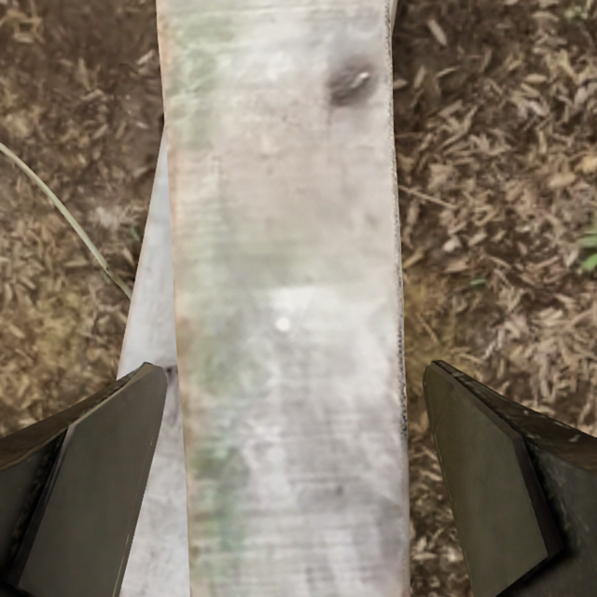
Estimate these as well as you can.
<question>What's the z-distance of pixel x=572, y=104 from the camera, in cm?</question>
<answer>It's roughly 17.3 centimetres from the lens.</answer>
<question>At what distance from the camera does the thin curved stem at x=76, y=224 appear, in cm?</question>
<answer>Around 19.0 centimetres.</answer>
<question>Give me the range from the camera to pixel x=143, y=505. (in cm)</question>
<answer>17.6 centimetres, roughly.</answer>
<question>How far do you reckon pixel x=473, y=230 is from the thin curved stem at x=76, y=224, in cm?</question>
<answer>Just about 16.0 centimetres.</answer>
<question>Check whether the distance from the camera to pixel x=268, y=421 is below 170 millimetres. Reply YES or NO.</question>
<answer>YES</answer>
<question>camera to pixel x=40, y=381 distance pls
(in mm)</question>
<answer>205 millimetres, roughly.</answer>
